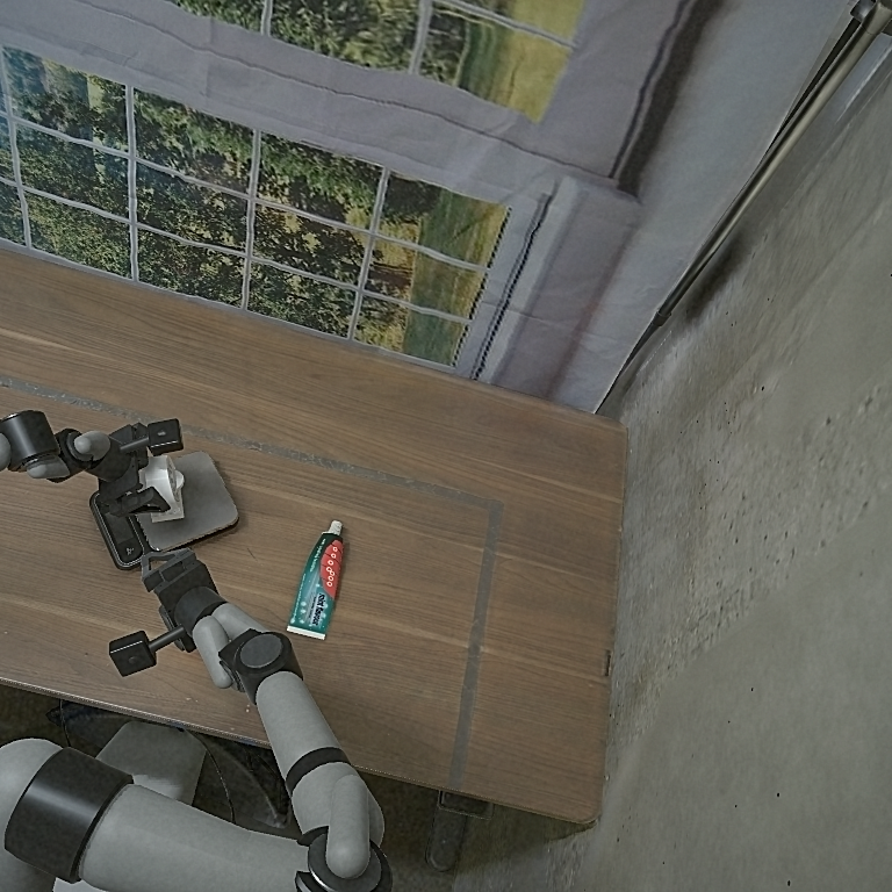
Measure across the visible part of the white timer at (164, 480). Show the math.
Real size ≈ 10.1 cm
Edge pixels: (161, 455), (170, 520)
Size in pixels = √((170 - 161)² + (520 - 455)²) = 66 px
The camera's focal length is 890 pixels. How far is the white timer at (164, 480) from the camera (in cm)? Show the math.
Depth = focal length × real size / size in pixels = 890 × 10.1 / 66 = 136.2 cm
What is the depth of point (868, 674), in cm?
82.0
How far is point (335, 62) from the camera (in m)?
1.240
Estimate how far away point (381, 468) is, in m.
1.555
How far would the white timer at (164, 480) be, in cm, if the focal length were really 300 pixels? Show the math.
Depth = focal length × real size / size in pixels = 300 × 10.1 / 66 = 45.9 cm
